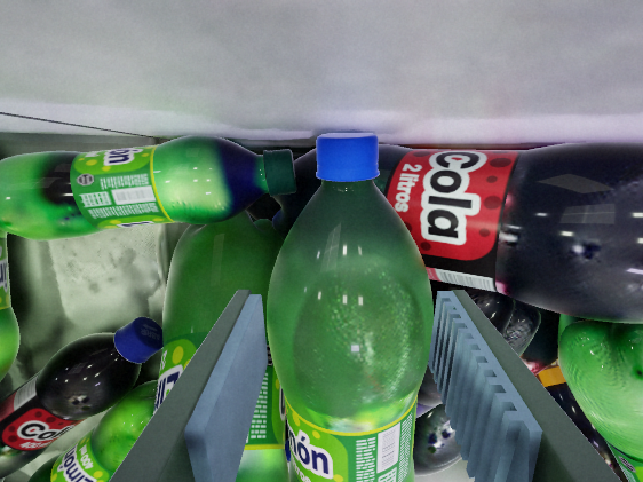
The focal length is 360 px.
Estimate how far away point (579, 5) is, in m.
0.036
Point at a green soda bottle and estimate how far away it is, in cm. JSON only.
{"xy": [324, 342], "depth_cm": 17.0}
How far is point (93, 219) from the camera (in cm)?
23.0
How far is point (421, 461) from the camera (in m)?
0.370
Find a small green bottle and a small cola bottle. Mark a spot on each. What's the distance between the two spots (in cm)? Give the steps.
Small green bottle: pixel (176, 180), depth ≈ 21.9 cm
Small cola bottle: pixel (32, 415), depth ≈ 26.2 cm
Difference in the image plane ≈ 20.2 cm
Depth difference = 26.2 - 21.9 = 4.3 cm
Straight-line distance = √(difference in the image plane² + depth difference²) = √(20.2² + 4.3²) = 20.7 cm
